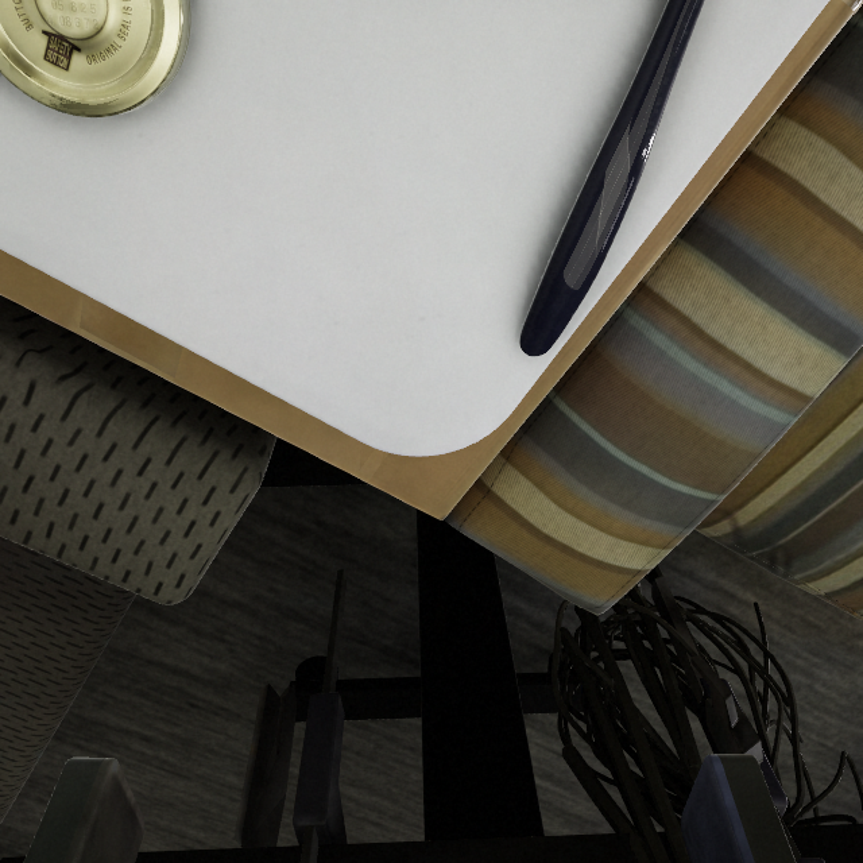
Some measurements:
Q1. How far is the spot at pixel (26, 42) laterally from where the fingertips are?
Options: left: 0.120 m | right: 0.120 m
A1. left: 0.120 m

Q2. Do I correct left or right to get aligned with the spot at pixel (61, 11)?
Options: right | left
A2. left

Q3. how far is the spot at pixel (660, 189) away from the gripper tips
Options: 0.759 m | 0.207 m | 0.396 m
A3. 0.207 m

